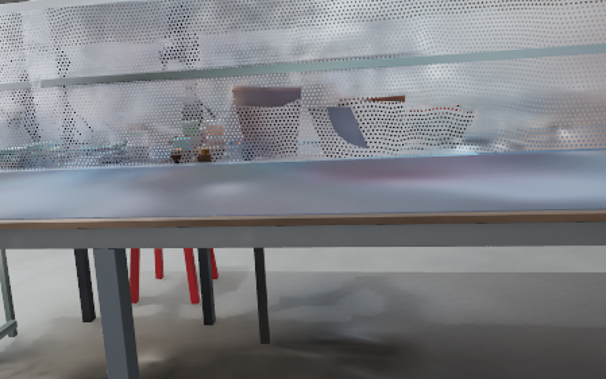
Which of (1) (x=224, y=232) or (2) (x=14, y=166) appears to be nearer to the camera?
(1) (x=224, y=232)

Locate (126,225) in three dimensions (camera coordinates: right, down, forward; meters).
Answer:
(-0.290, 0.060, 0.802)

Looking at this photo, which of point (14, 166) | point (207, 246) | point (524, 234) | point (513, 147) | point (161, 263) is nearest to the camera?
point (524, 234)

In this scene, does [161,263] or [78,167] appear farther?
[161,263]

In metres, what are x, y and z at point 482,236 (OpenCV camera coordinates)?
(0.260, 0.068, 0.741)

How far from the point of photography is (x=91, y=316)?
94.59 inches

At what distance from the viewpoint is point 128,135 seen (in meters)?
1.473

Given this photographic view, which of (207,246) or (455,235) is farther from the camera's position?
(207,246)

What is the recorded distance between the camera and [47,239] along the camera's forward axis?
32.53 inches

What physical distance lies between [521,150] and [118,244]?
3.371ft

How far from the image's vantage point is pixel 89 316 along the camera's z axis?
2.397m

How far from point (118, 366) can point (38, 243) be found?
0.826ft

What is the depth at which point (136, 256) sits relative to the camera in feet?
8.404

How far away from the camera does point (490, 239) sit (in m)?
0.740

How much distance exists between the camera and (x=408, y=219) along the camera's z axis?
29.36 inches

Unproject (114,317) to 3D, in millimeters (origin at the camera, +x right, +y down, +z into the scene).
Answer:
(-322, 218, 841)

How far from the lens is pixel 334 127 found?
134.3 centimetres

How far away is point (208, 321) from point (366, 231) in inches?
68.66

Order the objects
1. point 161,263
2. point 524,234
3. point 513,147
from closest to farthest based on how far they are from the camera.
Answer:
point 524,234, point 513,147, point 161,263

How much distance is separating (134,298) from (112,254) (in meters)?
1.917

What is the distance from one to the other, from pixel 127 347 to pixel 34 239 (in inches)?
9.63

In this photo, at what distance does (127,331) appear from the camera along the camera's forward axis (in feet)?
2.819

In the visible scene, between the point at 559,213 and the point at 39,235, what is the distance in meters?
0.816
